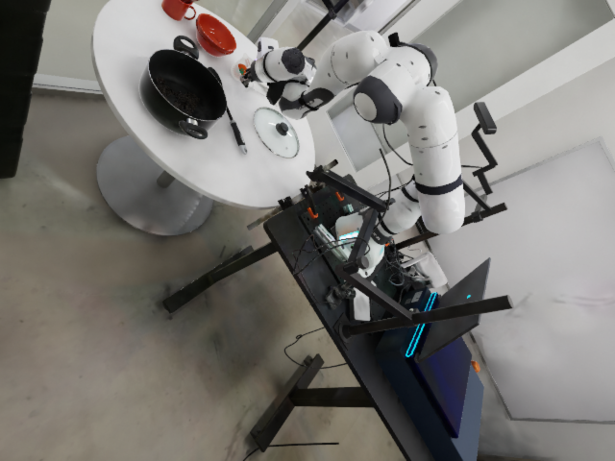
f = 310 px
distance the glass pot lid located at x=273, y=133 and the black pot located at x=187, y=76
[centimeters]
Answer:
36.8
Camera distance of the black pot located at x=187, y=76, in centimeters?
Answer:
102.5
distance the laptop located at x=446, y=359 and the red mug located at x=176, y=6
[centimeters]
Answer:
155.7
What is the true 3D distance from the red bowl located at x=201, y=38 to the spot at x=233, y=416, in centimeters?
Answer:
165.7
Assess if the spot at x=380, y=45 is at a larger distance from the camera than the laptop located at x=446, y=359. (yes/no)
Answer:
No
